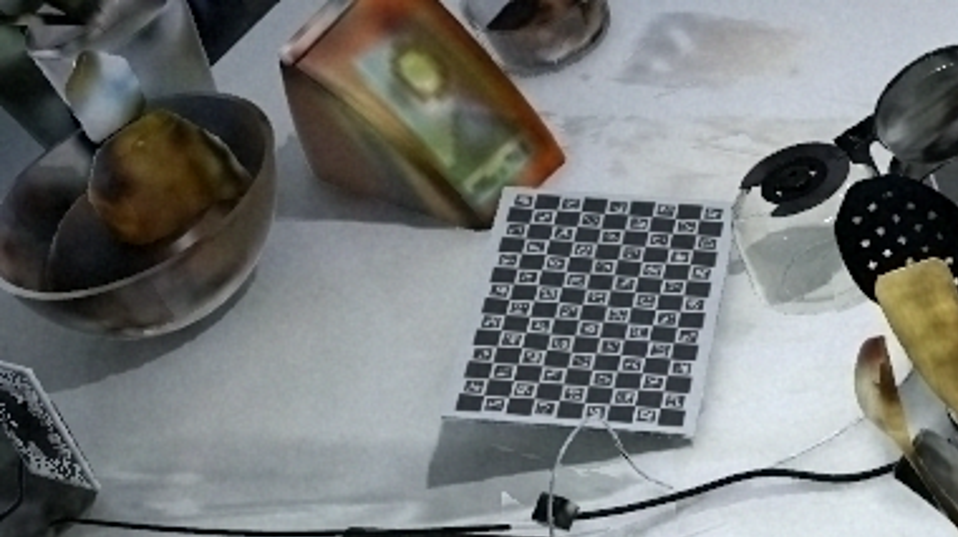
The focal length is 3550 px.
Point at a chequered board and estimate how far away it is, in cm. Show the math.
Position in the image: (613, 323)
Edge pixels: (471, 302), (715, 320)
Size in the image = sqrt((715 - 471)**2 + (320 - 302)**2) = 245 px
Actual size ~ 20.0 cm
Depth = focal length * actual size / size in the image = 3550 * 20.0 / 245 = 289.8 cm
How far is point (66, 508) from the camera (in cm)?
292.7
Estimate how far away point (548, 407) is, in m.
2.789
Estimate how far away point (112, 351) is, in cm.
313.0
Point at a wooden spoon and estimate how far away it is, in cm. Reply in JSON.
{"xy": [881, 397], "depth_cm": 226.8}
